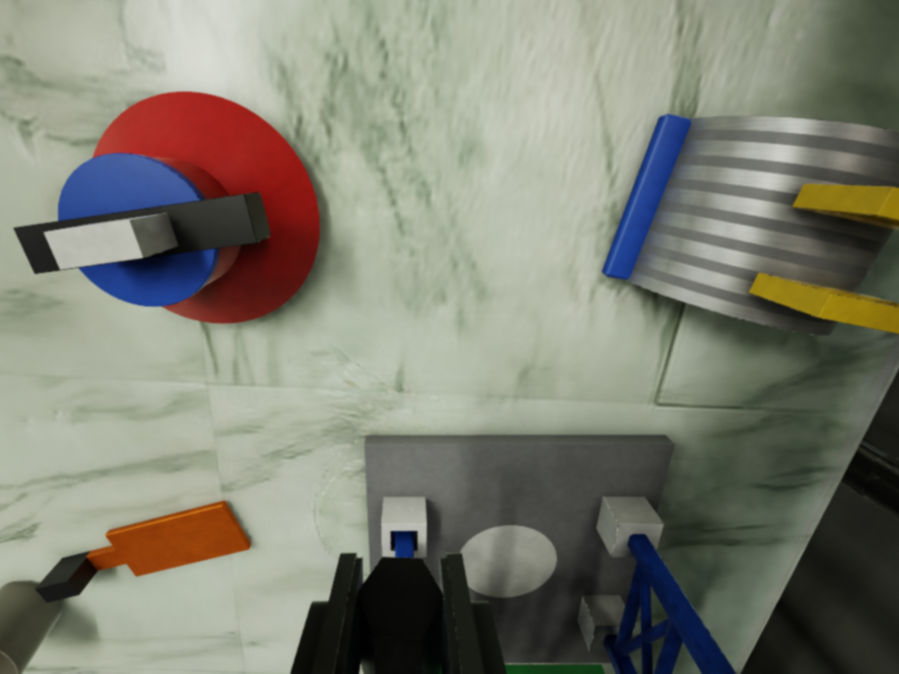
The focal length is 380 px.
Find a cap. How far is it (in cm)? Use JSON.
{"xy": [114, 235], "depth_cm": 13.5}
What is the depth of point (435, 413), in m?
0.262
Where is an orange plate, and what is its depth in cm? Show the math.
Pixel: (172, 542)
Endpoints: (47, 574), (239, 523)
Apparent size = √((239 − 47)² + (574 − 523)²) = 199 px
Actual size ≈ 15.5 cm
Distance = focal length × actual size ÷ apparent size = 380 × 15.5 ÷ 199 = 29.6 cm
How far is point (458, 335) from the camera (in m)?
0.244
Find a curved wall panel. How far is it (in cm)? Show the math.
Pixel: (810, 184)
Endpoints: (756, 323), (772, 116)
Apparent size = √((772 − 756)² + (323 − 116)²) = 208 px
Actual size ≈ 9.4 cm
Distance = focal length × actual size ÷ apparent size = 380 × 9.4 ÷ 208 = 17.2 cm
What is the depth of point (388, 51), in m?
0.194
